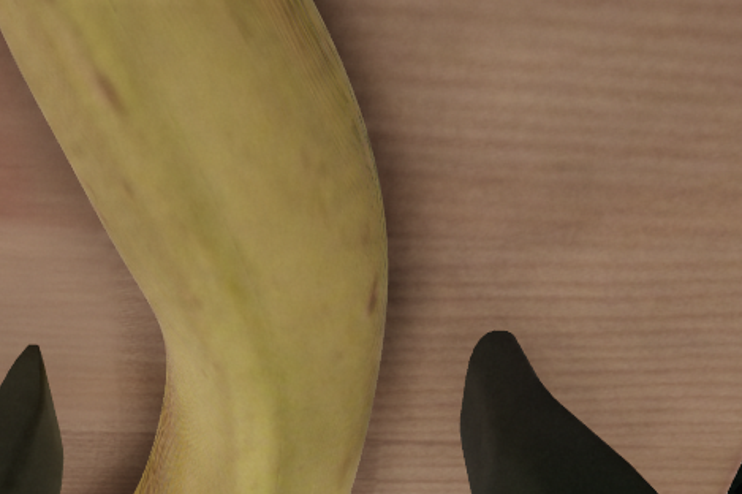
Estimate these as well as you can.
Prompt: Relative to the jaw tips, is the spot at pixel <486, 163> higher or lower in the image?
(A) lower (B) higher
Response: B

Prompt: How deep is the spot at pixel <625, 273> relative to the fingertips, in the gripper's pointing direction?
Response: 23 mm

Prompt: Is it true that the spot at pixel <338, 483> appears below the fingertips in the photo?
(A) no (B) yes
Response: B

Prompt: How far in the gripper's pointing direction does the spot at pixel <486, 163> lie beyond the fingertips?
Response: 23 mm

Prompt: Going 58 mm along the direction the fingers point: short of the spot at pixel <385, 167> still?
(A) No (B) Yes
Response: A

